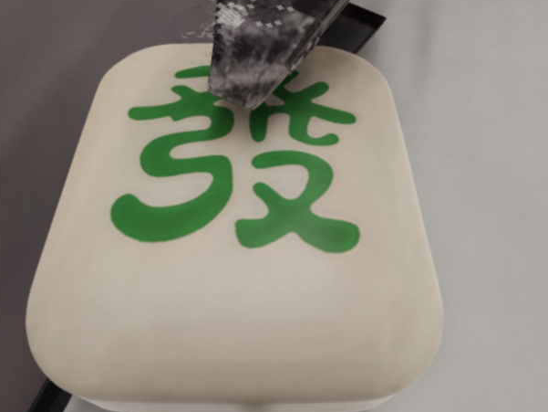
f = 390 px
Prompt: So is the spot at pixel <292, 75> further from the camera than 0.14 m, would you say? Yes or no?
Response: no

